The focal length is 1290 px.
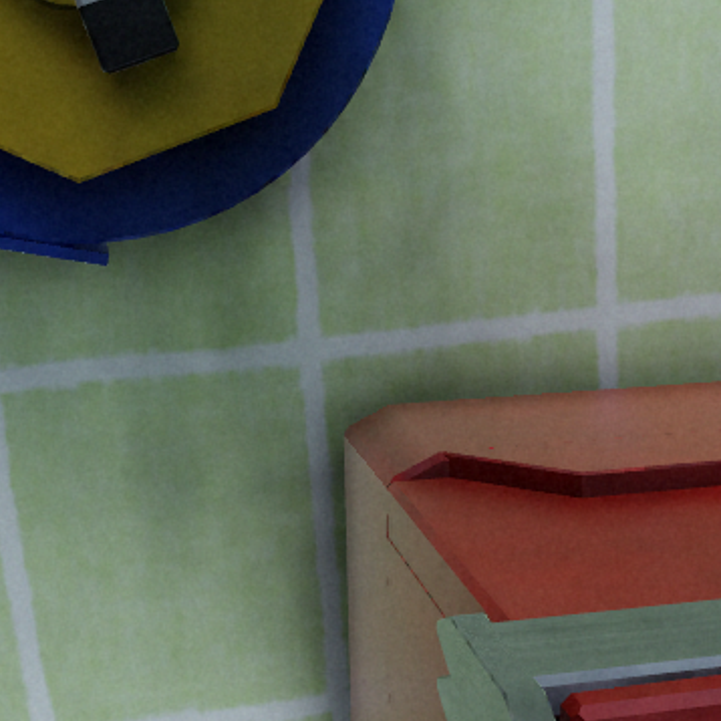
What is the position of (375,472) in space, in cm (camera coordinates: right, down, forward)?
(0.2, 1.3, 14.5)

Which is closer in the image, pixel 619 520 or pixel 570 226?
pixel 619 520

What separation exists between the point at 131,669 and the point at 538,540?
68mm

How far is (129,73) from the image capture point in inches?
4.53

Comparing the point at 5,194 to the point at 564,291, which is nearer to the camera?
the point at 5,194

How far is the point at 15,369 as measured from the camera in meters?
0.154

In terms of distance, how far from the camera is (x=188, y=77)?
0.381 ft

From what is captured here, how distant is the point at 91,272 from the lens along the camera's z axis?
154 mm

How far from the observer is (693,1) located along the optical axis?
16.3 centimetres

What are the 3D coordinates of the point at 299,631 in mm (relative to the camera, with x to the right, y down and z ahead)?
(-8, 36, 168)

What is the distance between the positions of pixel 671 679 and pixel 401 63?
0.090 m

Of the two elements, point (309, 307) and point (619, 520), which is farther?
point (309, 307)

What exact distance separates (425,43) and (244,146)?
41 mm

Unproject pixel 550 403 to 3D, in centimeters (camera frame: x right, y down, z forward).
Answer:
(2.4, 0.5, 16.2)

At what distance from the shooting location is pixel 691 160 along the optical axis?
16.7 centimetres

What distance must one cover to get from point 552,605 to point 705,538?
0.074 feet

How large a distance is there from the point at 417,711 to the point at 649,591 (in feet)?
0.116

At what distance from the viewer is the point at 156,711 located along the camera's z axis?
0.166m

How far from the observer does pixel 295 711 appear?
0.170 meters

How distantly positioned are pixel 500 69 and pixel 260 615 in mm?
75

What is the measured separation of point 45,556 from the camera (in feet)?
0.521
